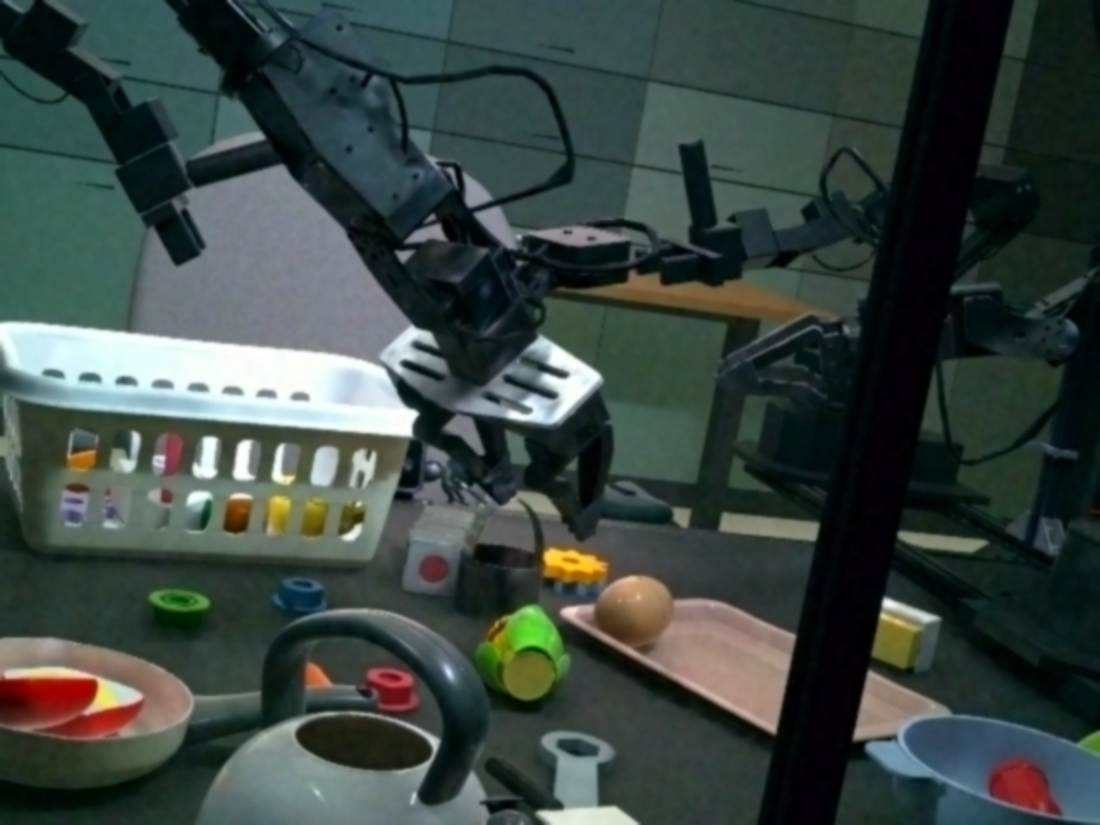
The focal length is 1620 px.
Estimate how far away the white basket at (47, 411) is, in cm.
101.1
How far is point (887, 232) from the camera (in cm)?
53.5
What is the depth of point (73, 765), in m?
0.671
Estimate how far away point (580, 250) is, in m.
0.890
